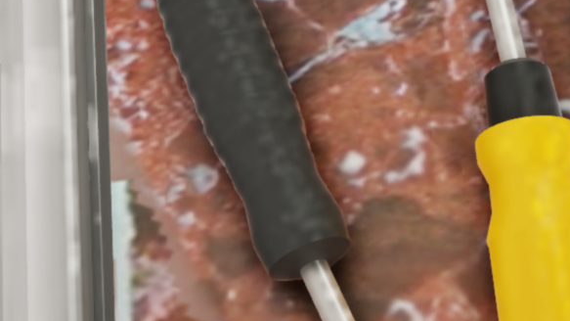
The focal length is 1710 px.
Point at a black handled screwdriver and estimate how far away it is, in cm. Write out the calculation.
Pixel: (216, 43)
Edge pixels: (246, 214), (323, 182)
Apparent size = sqrt((323 - 246)^2 + (214 - 182)^2) = 83 px
Physical size: about 1.6 cm
Distance = focal length * physical size / apparent size = 1710 * 1.6 / 83 = 33.0 cm
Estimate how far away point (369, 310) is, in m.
0.323
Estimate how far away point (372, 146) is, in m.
0.337
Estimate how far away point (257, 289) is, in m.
0.328
